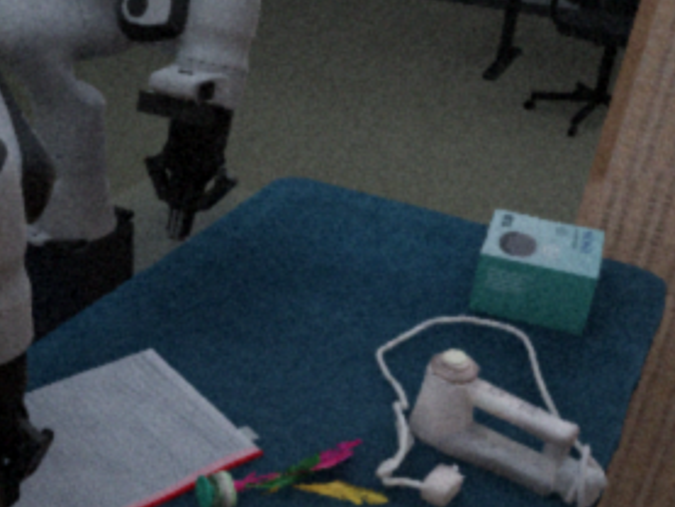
Q1. What distance is point (64, 227) from the camera at? Reply in plain English.
A1. 56.3 inches.

Q2. Need to know if the white handheld steamer at (547, 474) is further from the camera than the teal box at (549, 254).
A2. no

Q3. Need depth of the colourful feather shuttlecock at (225, 488) from the camera. Reply in plain English.
A3. About 37.5 inches.

Q4. What is the range offset of point (76, 179) behind point (86, 425)? Reply in plain English.
A4. by 13.8 inches

Q5. How far does the camera sit from point (23, 291)? Reply in plain English.
A5. The depth is 28.5 inches.

Q6. Which one's nearer, point (203, 447) or point (98, 103)? Reply in plain English.
A6. It's point (203, 447).

Q7. Quick sanity check: point (106, 439) more than 70 inches out from the camera?
A7. no

